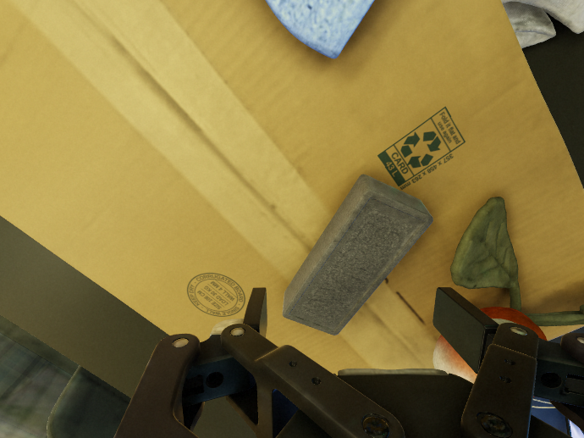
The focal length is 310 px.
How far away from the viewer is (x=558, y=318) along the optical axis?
0.236m

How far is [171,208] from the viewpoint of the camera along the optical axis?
0.235 m

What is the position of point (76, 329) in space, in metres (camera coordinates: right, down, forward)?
(-0.498, 0.256, 0.699)

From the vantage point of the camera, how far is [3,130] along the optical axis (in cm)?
21.2

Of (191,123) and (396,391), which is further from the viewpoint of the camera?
(191,123)

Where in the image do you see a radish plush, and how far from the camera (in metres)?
(482, 257), 0.220 metres

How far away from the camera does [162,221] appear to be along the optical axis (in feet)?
0.789

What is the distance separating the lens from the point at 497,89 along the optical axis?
188 mm

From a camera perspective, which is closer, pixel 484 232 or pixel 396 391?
pixel 396 391

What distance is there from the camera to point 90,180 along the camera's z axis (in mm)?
226

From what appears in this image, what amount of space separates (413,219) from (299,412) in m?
0.152

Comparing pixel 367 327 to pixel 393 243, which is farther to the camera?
pixel 367 327

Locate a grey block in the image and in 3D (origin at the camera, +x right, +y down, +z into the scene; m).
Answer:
(354, 265), at (0.044, 0.033, 0.219)

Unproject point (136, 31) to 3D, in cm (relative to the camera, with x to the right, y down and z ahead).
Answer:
(-9.0, -10.9, 17.9)

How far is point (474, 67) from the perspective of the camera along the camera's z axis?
0.183m

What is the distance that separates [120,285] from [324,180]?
0.206 meters

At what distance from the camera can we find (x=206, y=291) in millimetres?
274

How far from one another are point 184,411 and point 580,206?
280 millimetres

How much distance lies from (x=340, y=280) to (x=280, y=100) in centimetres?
13.2
